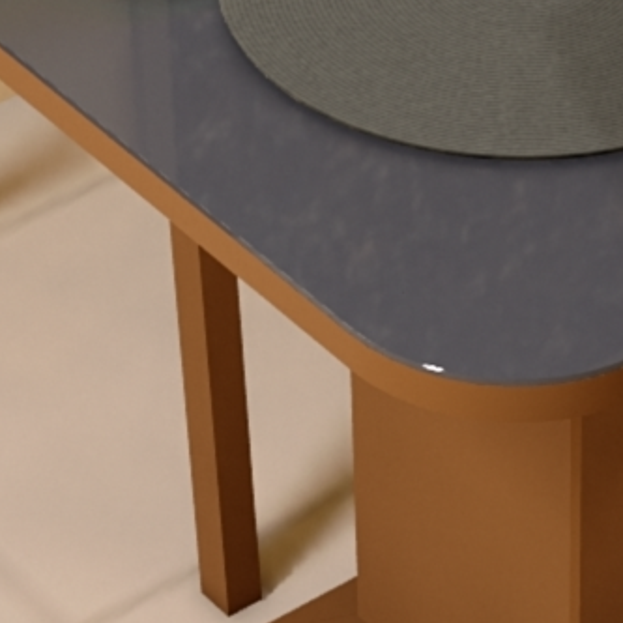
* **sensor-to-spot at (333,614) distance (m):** 3.53
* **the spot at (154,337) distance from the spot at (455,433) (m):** 0.61
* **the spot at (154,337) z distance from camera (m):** 3.83
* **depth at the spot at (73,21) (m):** 2.86
